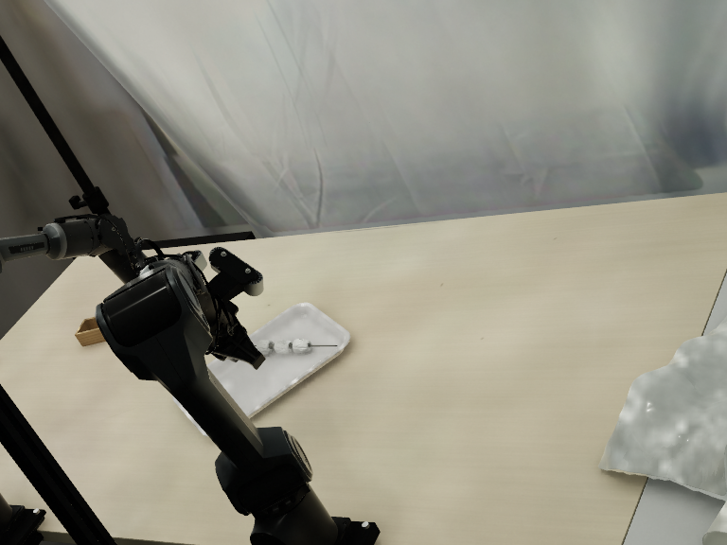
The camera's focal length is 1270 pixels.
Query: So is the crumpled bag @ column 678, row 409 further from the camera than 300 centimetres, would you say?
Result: no
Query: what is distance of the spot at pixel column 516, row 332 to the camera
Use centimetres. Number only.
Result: 182
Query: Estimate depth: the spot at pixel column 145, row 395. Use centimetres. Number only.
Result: 211
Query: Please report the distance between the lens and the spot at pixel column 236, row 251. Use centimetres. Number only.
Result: 240
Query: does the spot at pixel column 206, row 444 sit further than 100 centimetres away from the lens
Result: yes
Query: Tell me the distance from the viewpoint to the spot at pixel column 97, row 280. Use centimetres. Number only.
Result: 256
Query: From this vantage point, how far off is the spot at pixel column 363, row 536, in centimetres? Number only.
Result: 155
